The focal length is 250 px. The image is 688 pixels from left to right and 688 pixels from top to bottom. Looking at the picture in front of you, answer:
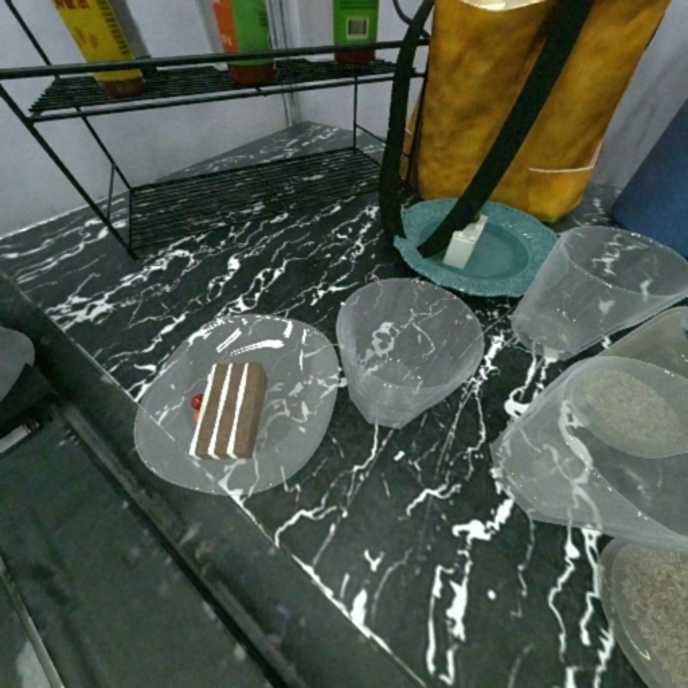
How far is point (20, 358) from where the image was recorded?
0.724 ft

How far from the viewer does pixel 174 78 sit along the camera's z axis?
0.980 ft

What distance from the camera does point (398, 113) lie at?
28.3 cm

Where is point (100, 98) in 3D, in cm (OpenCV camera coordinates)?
(-24.0, -24.2, 24.7)

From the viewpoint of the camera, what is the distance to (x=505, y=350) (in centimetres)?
24.3

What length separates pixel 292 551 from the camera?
0.157m

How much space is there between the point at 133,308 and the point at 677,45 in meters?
0.779

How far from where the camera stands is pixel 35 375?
0.214 meters

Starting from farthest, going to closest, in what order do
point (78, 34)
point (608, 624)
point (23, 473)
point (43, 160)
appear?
point (43, 160), point (78, 34), point (23, 473), point (608, 624)

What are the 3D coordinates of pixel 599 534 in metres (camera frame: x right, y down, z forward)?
(0.165, 0.122, 0.161)

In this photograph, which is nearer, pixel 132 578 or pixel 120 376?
pixel 132 578

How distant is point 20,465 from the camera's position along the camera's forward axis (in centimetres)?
18.3

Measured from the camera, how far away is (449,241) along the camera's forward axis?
0.949 ft

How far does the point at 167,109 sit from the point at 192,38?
13.1 cm

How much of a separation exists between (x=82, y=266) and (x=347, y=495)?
1.382 feet

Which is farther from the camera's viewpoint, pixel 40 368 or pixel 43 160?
pixel 43 160

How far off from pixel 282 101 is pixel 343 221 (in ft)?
1.740

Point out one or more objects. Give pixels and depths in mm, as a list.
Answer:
- clear cup (591, 414): 162 mm
- black wire dish rack (184, 77): 308 mm
- clear plate (164, 433): 187 mm
